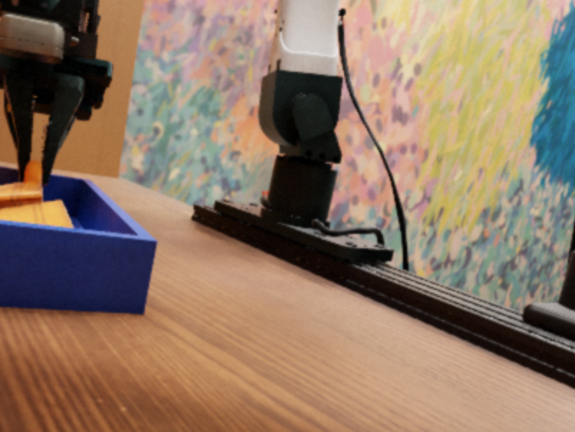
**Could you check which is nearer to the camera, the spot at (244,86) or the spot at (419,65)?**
spot at (244,86)

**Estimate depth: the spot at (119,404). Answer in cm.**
17.1

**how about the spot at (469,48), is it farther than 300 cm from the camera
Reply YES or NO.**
NO

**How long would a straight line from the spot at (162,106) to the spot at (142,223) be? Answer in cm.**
61.6

